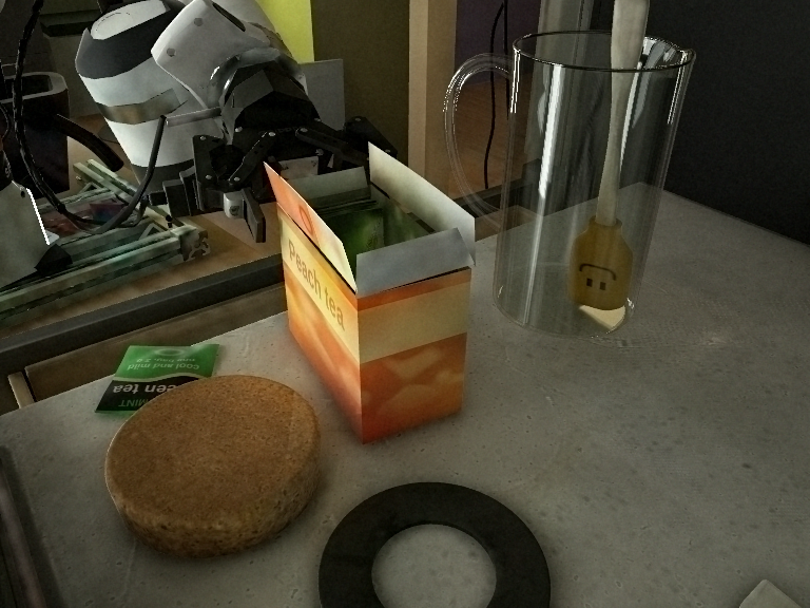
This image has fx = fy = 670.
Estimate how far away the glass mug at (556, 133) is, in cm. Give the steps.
Physical span ≈ 22.0 cm
Edge pixels: (511, 321), (582, 29)
Span in the image = √((582 - 511)² + (321 - 29)²) = 301 px
Depth = focal length · physical span / span in the image = 670 · 22.0 / 301 = 49.0 cm
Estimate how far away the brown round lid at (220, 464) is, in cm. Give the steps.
Physical span ≈ 11.2 cm
Edge pixels: (115, 504), (320, 427)
Span in the image = √((320 - 115)² + (504 - 427)²) = 219 px
Depth = focal length · physical span / span in the image = 670 · 11.2 / 219 = 34.3 cm
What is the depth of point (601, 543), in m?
0.351
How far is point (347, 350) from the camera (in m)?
0.389
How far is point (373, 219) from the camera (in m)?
0.465
